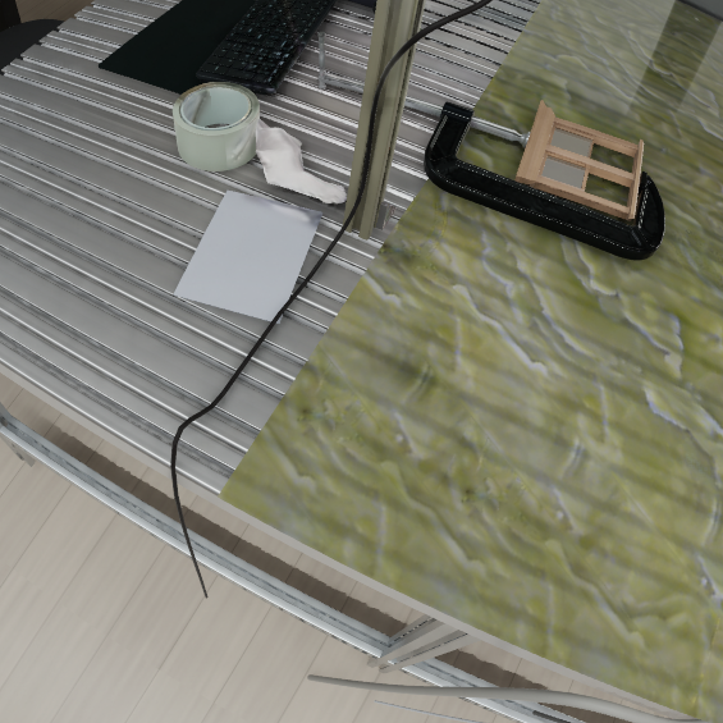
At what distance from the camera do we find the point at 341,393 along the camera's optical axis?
0.59 m

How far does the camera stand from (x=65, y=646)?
1.09 metres

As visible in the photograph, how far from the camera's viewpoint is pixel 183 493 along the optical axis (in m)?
1.28

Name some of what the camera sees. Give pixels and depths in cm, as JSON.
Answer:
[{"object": "crumpled tissue", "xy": [284, 168], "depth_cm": 69.0}, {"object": "wooden sliding window", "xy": [563, 161], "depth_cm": 75.4}, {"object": "note paper", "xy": [251, 238], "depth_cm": 66.1}, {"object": "black keyboard", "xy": [282, 17], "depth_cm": 84.6}]

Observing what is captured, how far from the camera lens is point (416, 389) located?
1.956 feet

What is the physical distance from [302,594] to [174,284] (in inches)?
24.07

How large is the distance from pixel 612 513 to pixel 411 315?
26.6 centimetres

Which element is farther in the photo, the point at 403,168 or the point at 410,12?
the point at 403,168

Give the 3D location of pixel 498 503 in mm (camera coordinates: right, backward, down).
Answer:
(117, -550, 121)

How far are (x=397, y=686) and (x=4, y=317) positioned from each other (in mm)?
649

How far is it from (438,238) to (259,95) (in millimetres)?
308

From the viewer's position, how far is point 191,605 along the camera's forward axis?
3.840ft

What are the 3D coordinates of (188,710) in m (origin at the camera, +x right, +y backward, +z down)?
(-0.306, -1.071, 0.645)

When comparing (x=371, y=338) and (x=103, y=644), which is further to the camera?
(x=103, y=644)

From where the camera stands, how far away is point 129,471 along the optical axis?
4.225 feet

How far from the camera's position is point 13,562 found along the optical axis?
1159mm

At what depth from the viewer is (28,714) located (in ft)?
3.34

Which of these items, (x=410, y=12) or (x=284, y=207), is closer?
(x=410, y=12)
